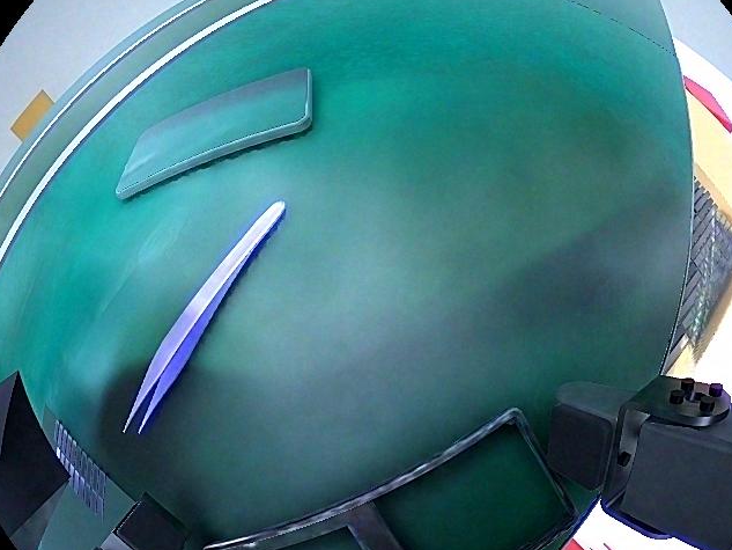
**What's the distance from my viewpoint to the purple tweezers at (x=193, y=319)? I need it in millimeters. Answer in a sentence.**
The depth of the purple tweezers at (x=193, y=319) is 108 millimeters.

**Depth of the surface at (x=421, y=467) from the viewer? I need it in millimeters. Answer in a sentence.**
From where the picture was taken, the surface at (x=421, y=467) is about 78 millimeters away.

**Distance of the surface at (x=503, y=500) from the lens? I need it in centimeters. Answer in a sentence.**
The distance between the lens and the surface at (x=503, y=500) is 7.5 centimeters.

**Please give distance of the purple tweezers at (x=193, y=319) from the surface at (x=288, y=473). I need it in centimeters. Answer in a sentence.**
The vector from the purple tweezers at (x=193, y=319) to the surface at (x=288, y=473) has a length of 6.8 centimeters.

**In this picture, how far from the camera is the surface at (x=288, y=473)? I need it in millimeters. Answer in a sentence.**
Seen from the camera, the surface at (x=288, y=473) lies at a depth of 89 millimeters.

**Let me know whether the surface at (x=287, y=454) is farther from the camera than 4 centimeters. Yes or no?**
Yes

